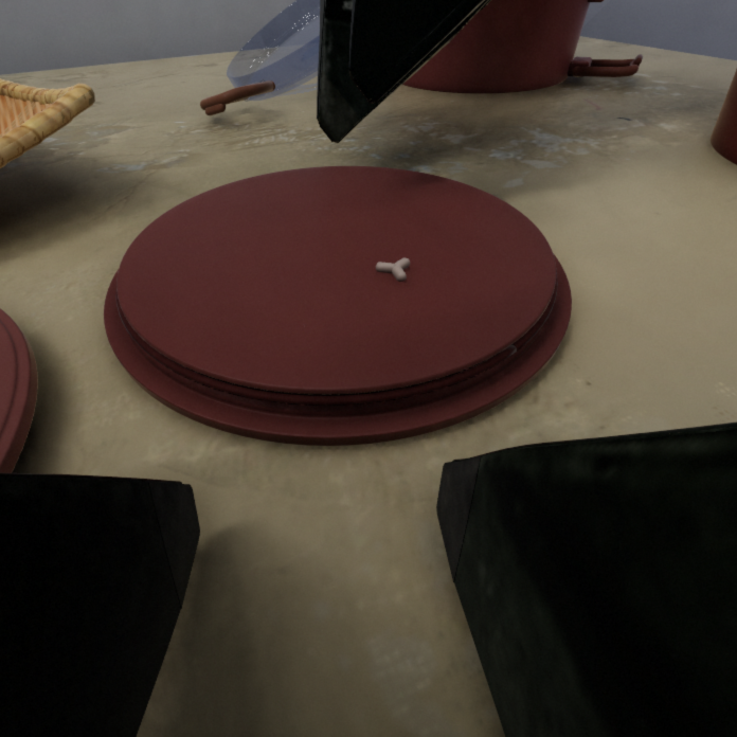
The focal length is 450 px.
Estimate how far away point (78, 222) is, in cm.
18.8
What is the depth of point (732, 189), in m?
0.190
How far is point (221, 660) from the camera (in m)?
0.070
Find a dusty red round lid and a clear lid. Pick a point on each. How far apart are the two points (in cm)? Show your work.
Dusty red round lid: pixel (391, 326), depth ≈ 11.0 cm
Clear lid: pixel (291, 45), depth ≈ 35.9 cm
Difference across the image ≈ 24.4 cm
Depth difference = 35.9 − 11.0 = 24.9 cm
Distance = √(difference across the image² + depth difference²) = √(24.4² + 24.9²) = 34.9 cm
